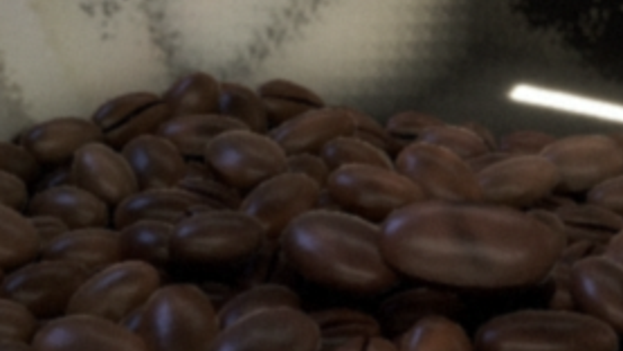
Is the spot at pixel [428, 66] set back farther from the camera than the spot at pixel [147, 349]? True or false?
true
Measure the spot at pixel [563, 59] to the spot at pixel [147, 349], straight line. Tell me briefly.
~8.0 cm
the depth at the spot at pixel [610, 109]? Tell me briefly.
Looks like 20.3 cm.
